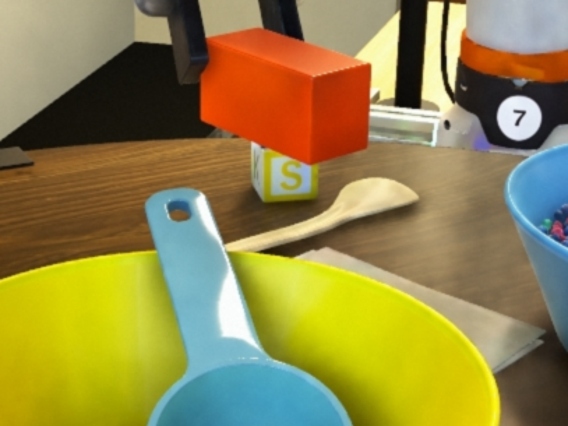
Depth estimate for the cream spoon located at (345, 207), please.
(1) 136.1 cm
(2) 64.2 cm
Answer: (2) 64.2 cm
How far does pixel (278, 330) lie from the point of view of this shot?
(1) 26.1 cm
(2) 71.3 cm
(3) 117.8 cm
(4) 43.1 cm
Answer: (4) 43.1 cm
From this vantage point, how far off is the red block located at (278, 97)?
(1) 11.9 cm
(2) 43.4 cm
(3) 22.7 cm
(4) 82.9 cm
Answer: (2) 43.4 cm
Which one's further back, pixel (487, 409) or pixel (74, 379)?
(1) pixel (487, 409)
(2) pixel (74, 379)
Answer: (2) pixel (74, 379)
